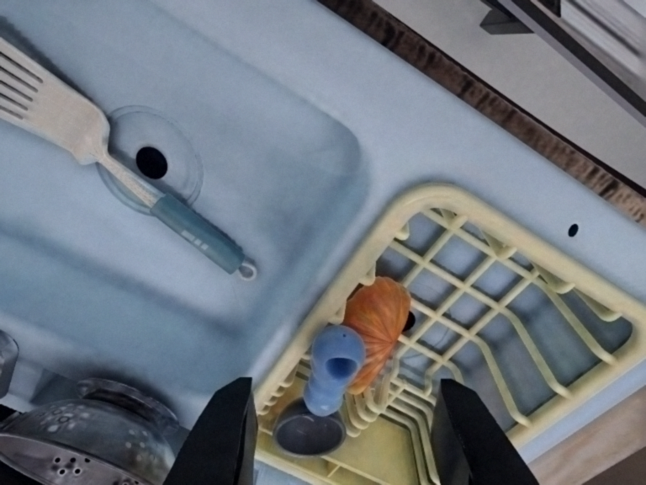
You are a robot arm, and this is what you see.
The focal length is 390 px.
Input: Guess how far pixel (203, 322) is from the lens. Tell me briefly.
Output: Looks like 26cm.
Input: Now determine: the spatula at (56, 105) or pixel (441, 449), which is farther from the camera? Answer in a sentence.
Output: I'd go with the spatula at (56, 105).
Input: How far is the blue handled scoop at (308, 425) from me, looking through this camera? Tell me briefly.
Output: 22cm.
